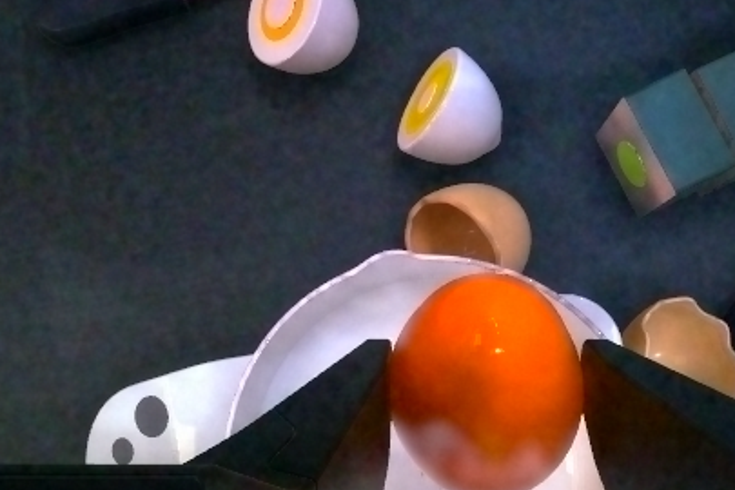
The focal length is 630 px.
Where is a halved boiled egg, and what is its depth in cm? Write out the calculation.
Location: (463, 120)
Endpoints: (435, 163), (479, 66)
Size in the image = √((479 - 435)² + (163 - 66)²) = 107 px
Real size ≈ 3.5 cm
Distance = focal length · real size / size in the image = 630 · 3.5 / 107 = 20.6 cm
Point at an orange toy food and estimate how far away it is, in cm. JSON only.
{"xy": [463, 407], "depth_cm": 8.3}
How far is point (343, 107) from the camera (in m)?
0.24
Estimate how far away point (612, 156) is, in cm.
23.3
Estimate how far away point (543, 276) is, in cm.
23.6
